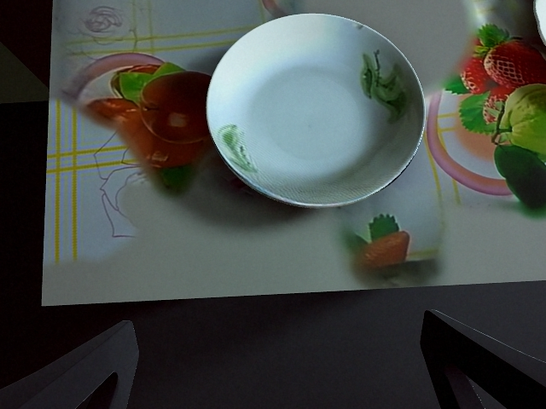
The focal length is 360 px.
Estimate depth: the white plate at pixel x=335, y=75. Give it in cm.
30.0 cm
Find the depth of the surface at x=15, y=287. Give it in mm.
1041 mm
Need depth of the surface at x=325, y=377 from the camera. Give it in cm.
97.6 cm
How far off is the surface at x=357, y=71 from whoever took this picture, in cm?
29.6 cm
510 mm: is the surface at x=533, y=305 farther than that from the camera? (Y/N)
Y
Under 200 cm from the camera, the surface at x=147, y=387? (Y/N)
Y
